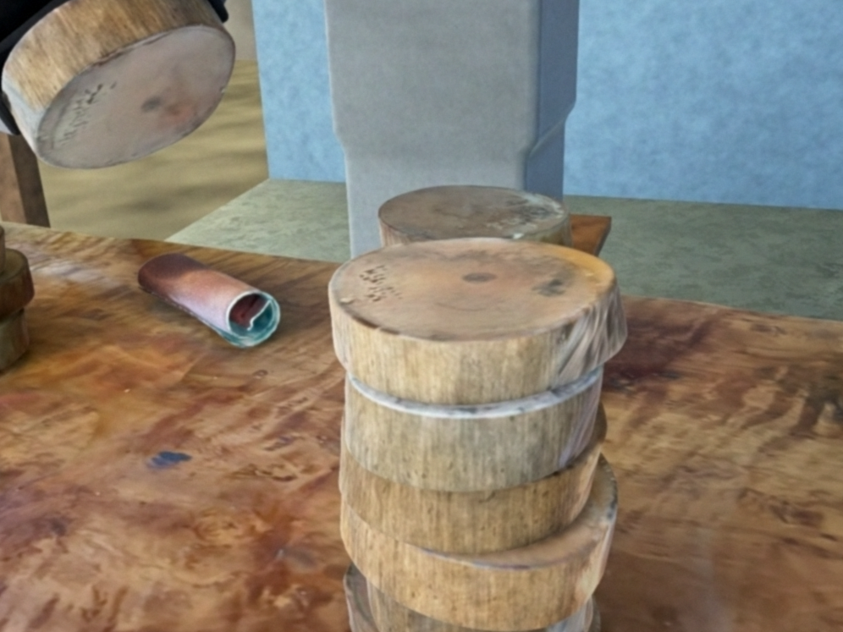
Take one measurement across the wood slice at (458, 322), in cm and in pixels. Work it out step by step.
True span ≈ 7.3 cm
Opposite edges: (332, 332), (623, 309)
Span in pixels = √((623 - 332)² + (332 - 309)²) = 292 px
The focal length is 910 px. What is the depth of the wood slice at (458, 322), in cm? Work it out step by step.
Depth = focal length × true span / span in pixels = 910 × 7.3 / 292 = 22.8 cm
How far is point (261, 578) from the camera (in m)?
0.305
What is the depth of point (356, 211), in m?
0.824
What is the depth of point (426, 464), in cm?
21.5
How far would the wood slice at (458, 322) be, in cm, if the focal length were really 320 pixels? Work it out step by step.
Depth = focal length × true span / span in pixels = 320 × 7.3 / 292 = 8.0 cm
